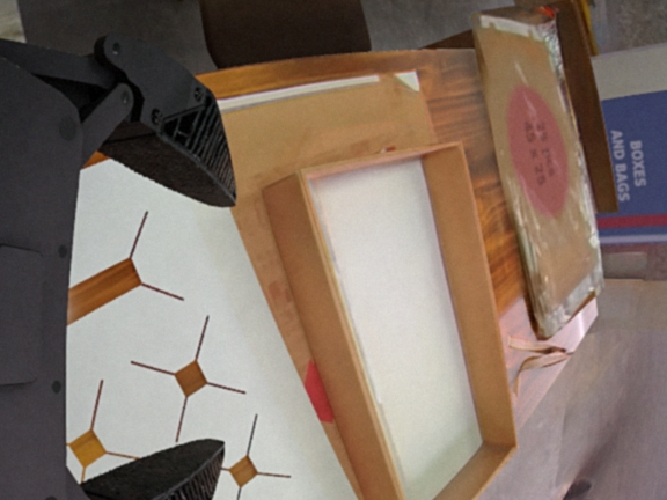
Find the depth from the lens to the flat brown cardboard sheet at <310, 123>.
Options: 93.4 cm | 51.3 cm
51.3 cm
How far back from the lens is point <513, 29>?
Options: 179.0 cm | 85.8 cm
85.8 cm
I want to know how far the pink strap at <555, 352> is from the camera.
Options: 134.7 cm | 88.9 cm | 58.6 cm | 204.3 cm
88.9 cm
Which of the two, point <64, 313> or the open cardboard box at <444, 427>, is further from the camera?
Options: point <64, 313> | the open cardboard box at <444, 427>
the open cardboard box at <444, 427>
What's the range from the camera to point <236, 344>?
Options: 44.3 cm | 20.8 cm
44.3 cm
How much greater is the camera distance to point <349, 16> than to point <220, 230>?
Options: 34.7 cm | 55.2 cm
55.2 cm
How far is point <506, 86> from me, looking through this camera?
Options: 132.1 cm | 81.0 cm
81.0 cm
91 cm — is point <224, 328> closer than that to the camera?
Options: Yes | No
Yes
